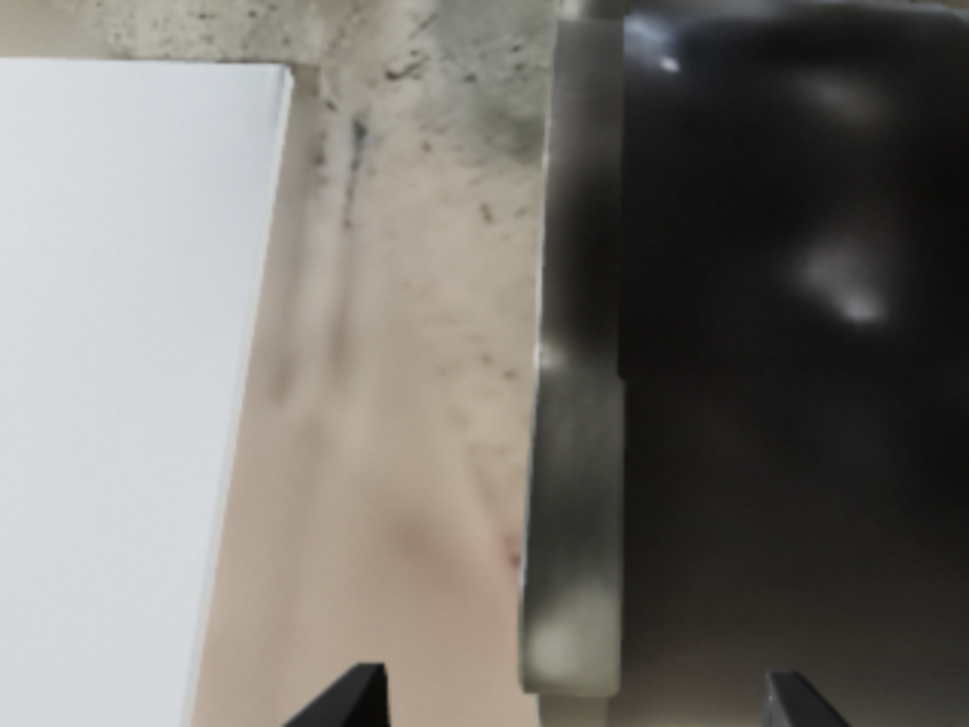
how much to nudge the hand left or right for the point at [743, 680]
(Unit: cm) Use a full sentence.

To line the gripper up with the point at [743, 680], it needs to move 2.1 cm right.

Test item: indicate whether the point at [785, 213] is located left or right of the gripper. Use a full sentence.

Relative to the gripper, the point at [785, 213] is on the right.

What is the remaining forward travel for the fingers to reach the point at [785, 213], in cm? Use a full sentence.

The forward distance from the fingertips along the tool axis to the point at [785, 213] is 4.1 cm.

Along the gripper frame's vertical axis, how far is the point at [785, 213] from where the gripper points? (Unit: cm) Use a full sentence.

The up/down offset of the point at [785, 213] from the tool axis, in the gripper's own frame, is 3.9 cm up.

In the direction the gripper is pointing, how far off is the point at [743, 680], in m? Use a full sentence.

The approach-axis offset between the TCP and the point at [743, 680] is 0.031 m.

